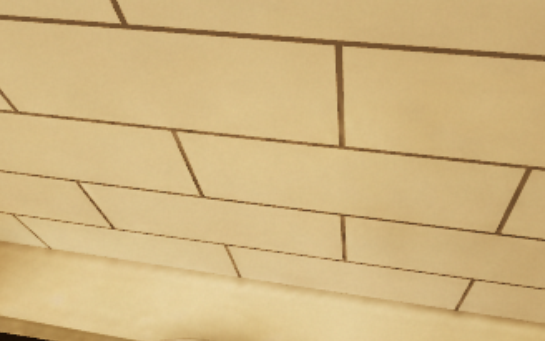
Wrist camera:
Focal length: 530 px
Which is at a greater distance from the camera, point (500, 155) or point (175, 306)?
Point (175, 306)
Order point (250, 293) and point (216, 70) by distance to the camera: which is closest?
Point (216, 70)
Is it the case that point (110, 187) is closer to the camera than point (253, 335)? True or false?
True
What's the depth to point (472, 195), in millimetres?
149 millimeters
